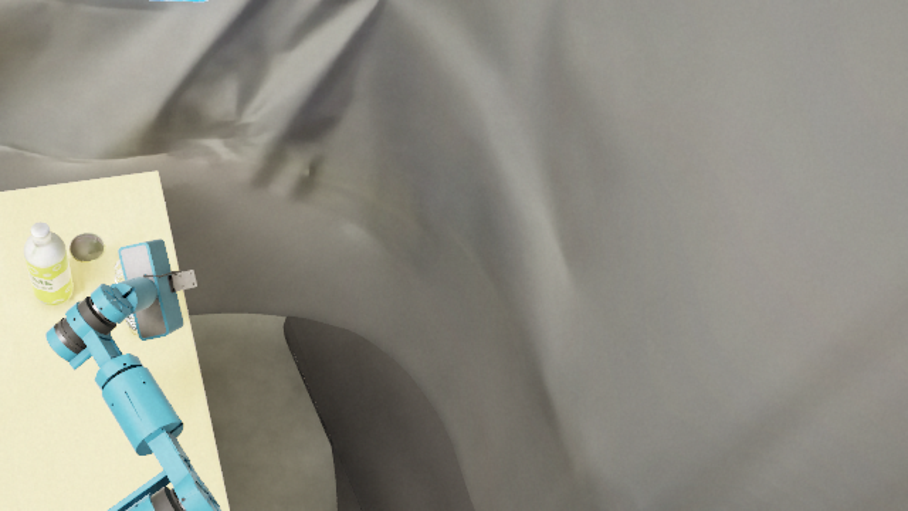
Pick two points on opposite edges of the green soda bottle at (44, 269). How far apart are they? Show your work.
Physical size ≈ 6.6 cm
Edge pixels: (28, 273), (69, 265)
Size in the image = √((69 − 28)² + (273 − 265)²) = 42 px
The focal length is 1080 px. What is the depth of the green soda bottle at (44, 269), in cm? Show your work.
Depth = focal length × physical size ÷ size in the image = 1080 × 6.6 ÷ 42 = 169.7 cm
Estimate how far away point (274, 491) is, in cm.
251.1
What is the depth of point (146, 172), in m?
2.029
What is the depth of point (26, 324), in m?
1.821
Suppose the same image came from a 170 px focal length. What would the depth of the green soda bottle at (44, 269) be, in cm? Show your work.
Depth = focal length × physical size ÷ size in the image = 170 × 6.6 ÷ 42 = 26.7 cm
